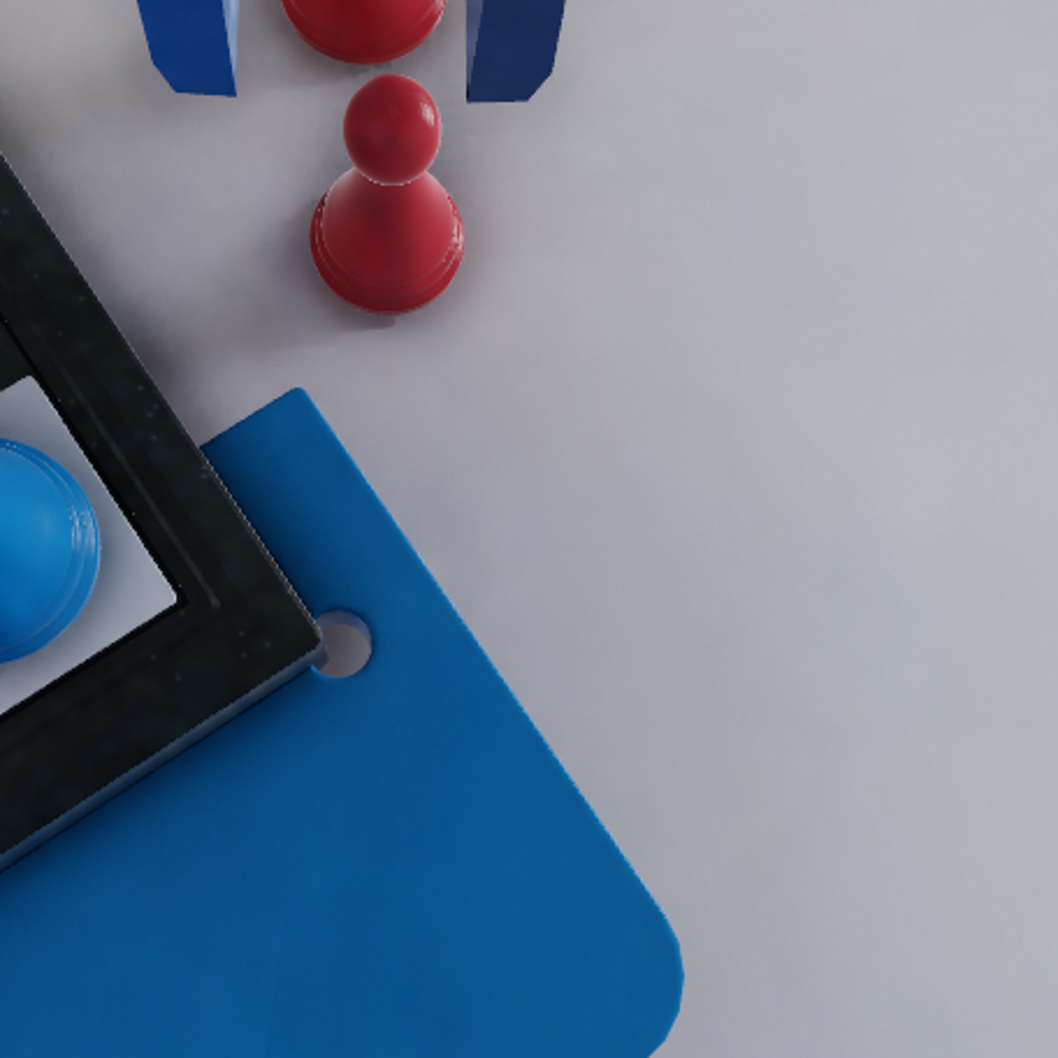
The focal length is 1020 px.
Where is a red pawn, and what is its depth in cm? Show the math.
Location: (390, 265)
Opposite edges: (324, 194), (447, 194)
Size in the image = 447 - 324 = 123 px
Physical size ≈ 1.1 cm
Depth = focal length * physical size / size in the image = 1020 * 1.1 / 123 = 9.1 cm
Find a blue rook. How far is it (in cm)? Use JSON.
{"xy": [22, 567], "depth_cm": 6.9}
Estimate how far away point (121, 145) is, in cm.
10.0
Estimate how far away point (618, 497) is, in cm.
9.7
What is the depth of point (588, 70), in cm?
10.3
